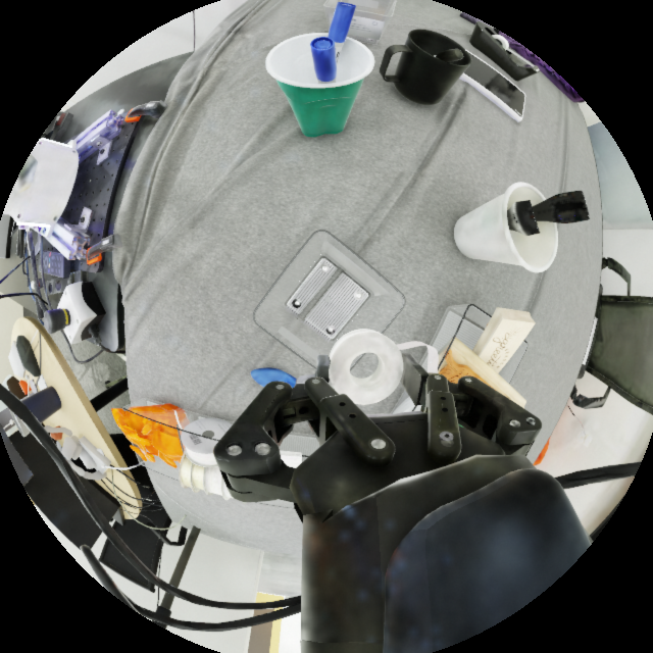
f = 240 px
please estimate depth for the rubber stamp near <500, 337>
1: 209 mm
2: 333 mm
1
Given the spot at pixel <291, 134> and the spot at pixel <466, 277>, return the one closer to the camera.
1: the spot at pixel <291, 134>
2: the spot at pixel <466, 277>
1
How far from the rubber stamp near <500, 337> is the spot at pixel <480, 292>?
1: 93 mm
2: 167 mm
1
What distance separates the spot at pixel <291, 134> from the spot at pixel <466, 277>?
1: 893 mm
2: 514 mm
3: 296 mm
3
